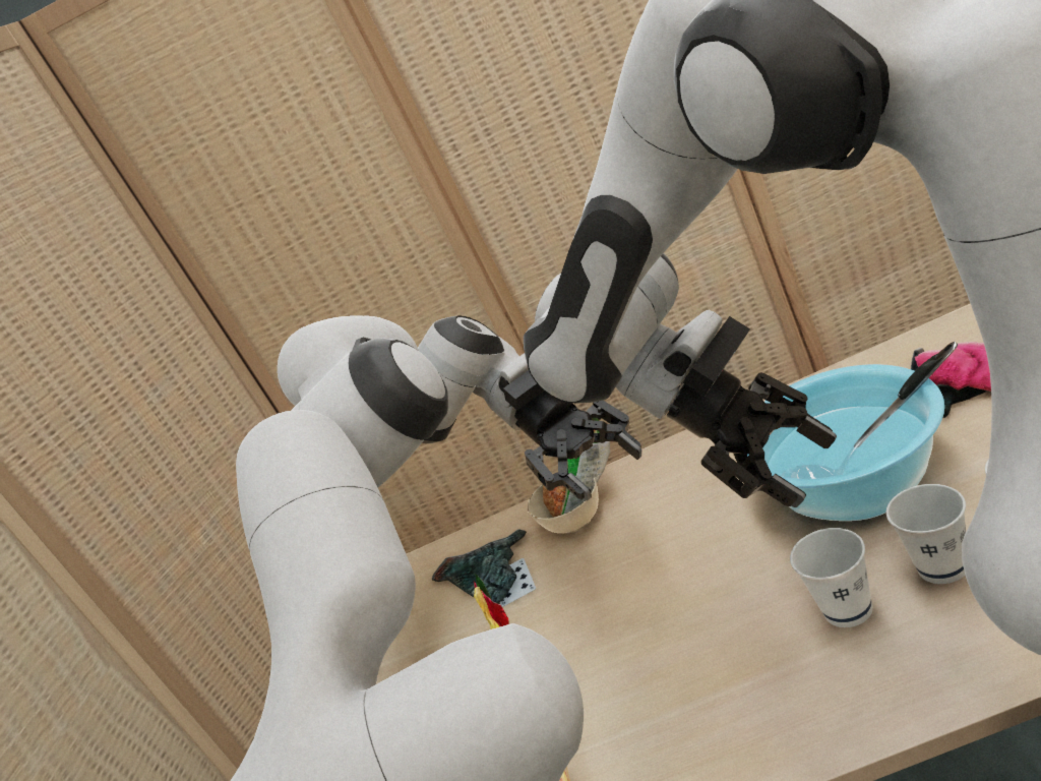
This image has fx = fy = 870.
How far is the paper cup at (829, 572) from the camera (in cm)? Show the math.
Actual size ≈ 10.7 cm
Endpoints: (824, 528), (836, 626)
Size in the image = √((836 − 824)² + (626 − 528)²) = 99 px
Depth = focal length × actual size ÷ size in the image = 870 × 10.7 ÷ 99 = 94.0 cm
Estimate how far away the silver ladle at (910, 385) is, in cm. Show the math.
Actual size ≈ 17.9 cm
Endpoints: (854, 447), (952, 341)
Size in the image = √((952 − 854)² + (447 − 341)²) = 144 px
Depth = focal length × actual size ÷ size in the image = 870 × 17.9 ÷ 144 = 108.1 cm
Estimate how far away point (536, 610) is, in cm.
122.6
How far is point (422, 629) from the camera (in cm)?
130.3
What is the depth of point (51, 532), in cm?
135.0
